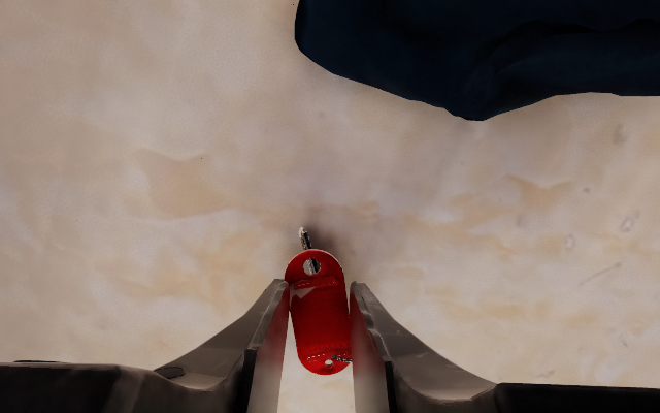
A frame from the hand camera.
Tell me the distance from the viewpoint to point <160, 202>. Use m.
Answer: Around 0.166 m.
So how far away from us is point <556, 288> in this picture, in m?
Answer: Around 0.177 m.
Out of the red key tag at <326, 292> and point <29, 218>, which is closer in?
Answer: The red key tag at <326, 292>.
In three-dimensional space, how far apart are point <608, 115> and the red key tag at <326, 292>, in m?
Answer: Around 0.130 m.
depth from camera for point <327, 92>
Use m.
Answer: Around 0.152 m.
I'm trying to figure out how much farther back point <606, 289> is than point <608, 115>. Any idea, in m?
Answer: Around 0.024 m.
So how far away from us is point <166, 323> in this picture, in m?
Answer: Around 0.185 m.
